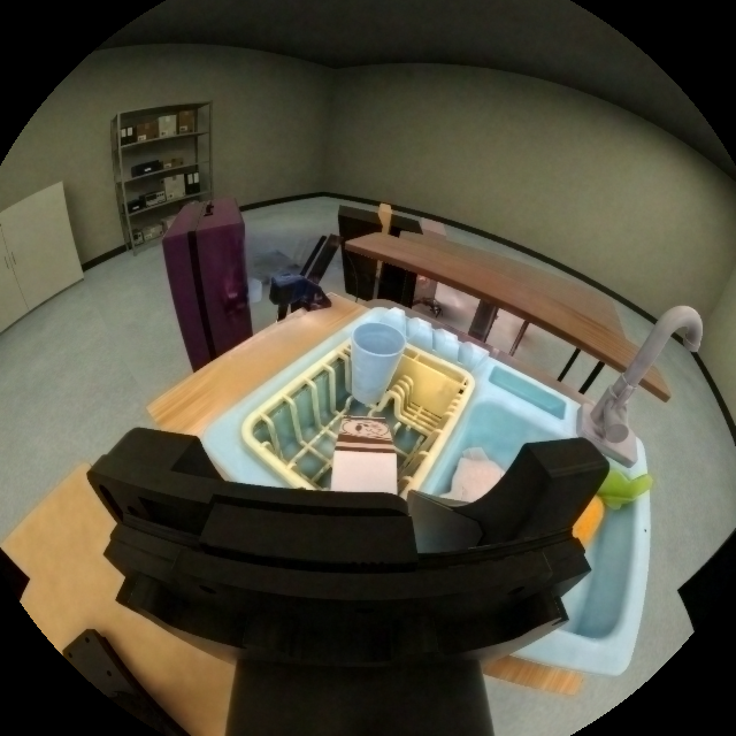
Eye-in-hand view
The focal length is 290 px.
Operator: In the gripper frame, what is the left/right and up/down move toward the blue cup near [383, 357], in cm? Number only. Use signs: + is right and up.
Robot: [2.1, 4.0]
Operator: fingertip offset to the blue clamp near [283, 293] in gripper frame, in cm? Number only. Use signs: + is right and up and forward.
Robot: [-11.7, 5.6, 32.7]
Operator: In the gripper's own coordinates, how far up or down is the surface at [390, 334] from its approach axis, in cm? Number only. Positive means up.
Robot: 4.6
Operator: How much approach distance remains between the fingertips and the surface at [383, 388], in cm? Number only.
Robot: 12.7
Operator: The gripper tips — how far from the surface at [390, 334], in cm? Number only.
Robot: 15.7
